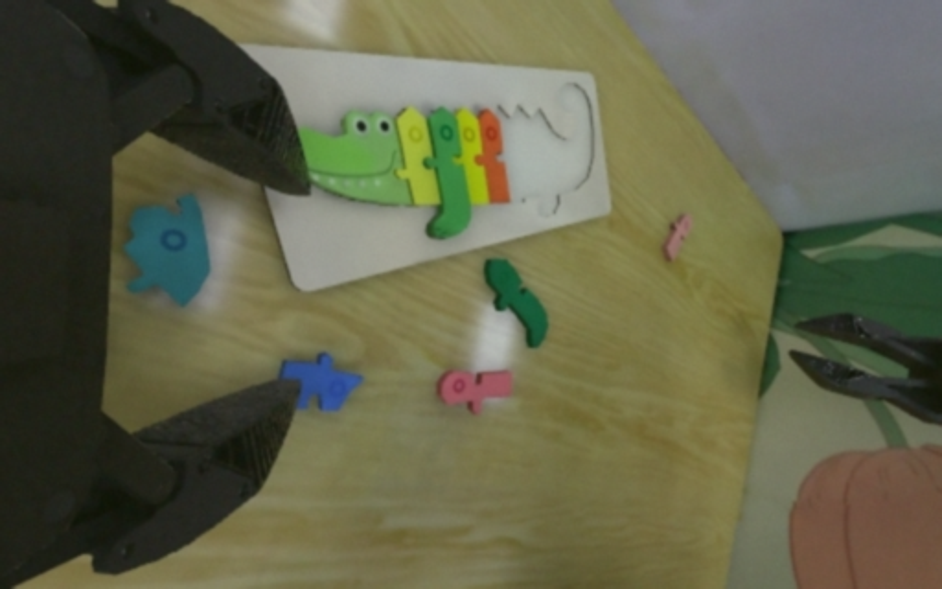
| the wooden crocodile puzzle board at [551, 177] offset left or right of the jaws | Right by 5.3 inches. |
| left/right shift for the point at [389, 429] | Right by 0.7 inches. |
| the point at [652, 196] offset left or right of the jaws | Right by 10.1 inches. |
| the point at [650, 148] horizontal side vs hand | Right. |
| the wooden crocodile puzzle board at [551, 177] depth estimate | 13.5 inches. |
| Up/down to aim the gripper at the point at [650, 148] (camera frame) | Up. |
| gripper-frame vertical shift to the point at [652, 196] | Up by 4.1 inches. |
